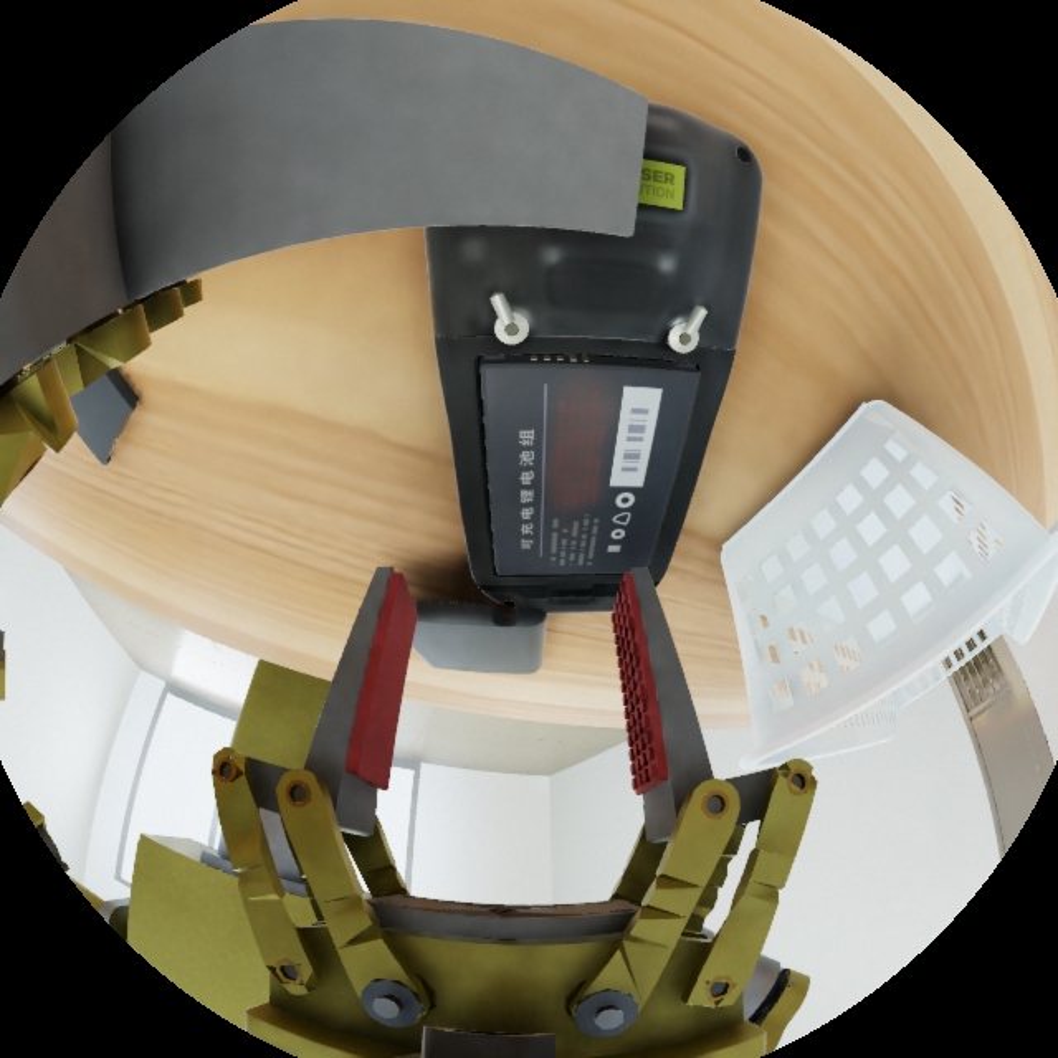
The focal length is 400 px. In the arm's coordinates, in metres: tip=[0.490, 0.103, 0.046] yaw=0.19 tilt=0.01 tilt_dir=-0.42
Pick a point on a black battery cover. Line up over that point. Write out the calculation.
Black battery cover: at (455, 629)
Spot straight below the gripper: (512, 552)
Gap right in the image ≈ -0.022 m
Gap up in the image ≈ -0.031 m
Image right, in the arm's axes = (cos(yaw), sin(yaw)) = (cos(0.19), sin(0.19)) = (0.982, 0.189)
Image up, in the arm's axes = (-sin(yaw), cos(yaw)) = (-0.189, 0.982)
Move = gap right * image right + gap up * image up = -0.022 * (0.982, 0.189) + (-0.031) * (-0.189, 0.982) = (-0.016, -0.035) m
Goal = tip + move = (0.490, 0.103) + (-0.016, -0.035) = (0.474, 0.068) m
Distance to move = sqrt((-0.016)^2 + (-0.035)^2) = 0.038 m
Already lined up (within 0.02 m)? 0.038 >= 0.02, so no
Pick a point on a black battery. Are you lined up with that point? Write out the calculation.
Black battery: at (557, 452)
Spot straight below the gripper: (512, 552)
Gap right in the image ≈ 0.012 m
Gap up in the image ≈ 0.038 m
Image right, in the arm's axes = (cos(yaw), sin(yaw)) = (cos(0.19), sin(0.19)) = (0.982, 0.189)
Image up, in the arm's axes = (-sin(yaw), cos(yaw)) = (-0.189, 0.982)
Move = gap right * image right + gap up * image up = 0.012 * (0.982, 0.189) + 0.038 * (-0.189, 0.982) = (0.005, 0.040) m
Goal = tip + move = (0.490, 0.103) + (0.005, 0.040) = (0.495, 0.143) m
Distance to move = sqrt(0.005^2 + 0.040^2) = 0.040 m
Lined up (within 0.02 m)? 0.040 >= 0.02, so no
